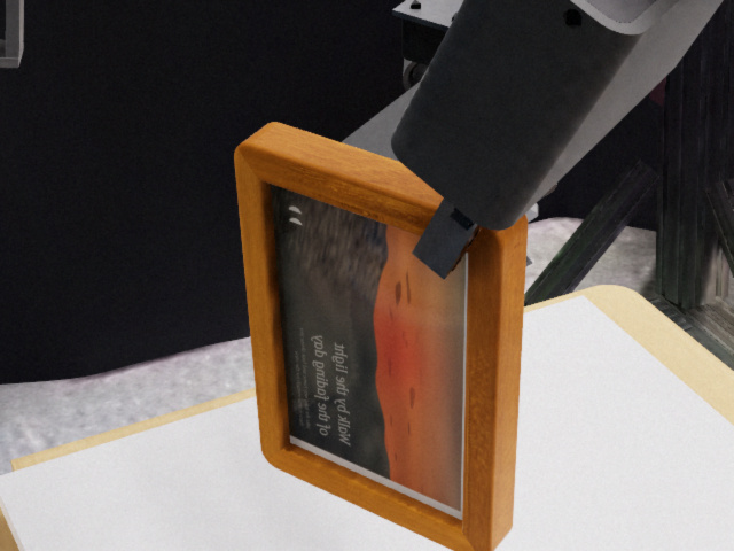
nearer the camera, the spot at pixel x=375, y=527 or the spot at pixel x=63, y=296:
The spot at pixel x=375, y=527
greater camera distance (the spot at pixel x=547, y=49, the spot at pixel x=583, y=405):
The spot at pixel x=583, y=405
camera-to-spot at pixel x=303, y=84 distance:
6.4 ft
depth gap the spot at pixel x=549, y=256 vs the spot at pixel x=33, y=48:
1.9 ft
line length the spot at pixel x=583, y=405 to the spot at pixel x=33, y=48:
3.3 ft
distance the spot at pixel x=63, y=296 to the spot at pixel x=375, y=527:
3.7 ft
